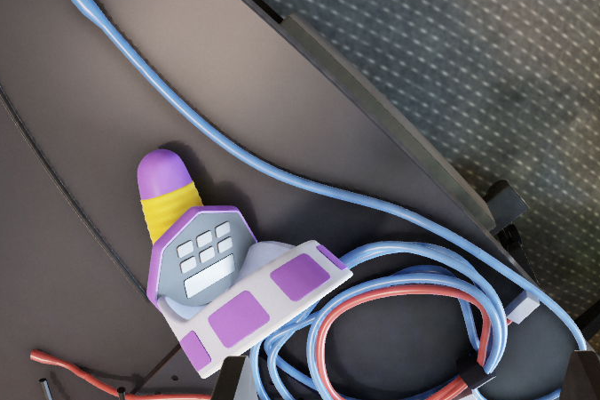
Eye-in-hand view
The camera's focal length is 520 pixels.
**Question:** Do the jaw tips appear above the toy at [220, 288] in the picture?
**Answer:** no

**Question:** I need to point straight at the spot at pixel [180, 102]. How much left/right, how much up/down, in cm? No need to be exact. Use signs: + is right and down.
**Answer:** -11, -4

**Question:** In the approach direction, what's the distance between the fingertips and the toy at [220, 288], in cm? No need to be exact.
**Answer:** 12

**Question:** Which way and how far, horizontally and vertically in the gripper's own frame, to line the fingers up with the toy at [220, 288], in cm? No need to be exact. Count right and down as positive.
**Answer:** -10, 6

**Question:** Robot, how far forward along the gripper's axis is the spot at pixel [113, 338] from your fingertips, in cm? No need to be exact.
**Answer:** 15

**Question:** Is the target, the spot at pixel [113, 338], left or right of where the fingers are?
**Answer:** left

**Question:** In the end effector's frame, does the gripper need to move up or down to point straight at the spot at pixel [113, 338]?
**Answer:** down

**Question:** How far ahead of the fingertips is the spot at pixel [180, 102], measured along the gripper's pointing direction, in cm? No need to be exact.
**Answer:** 14

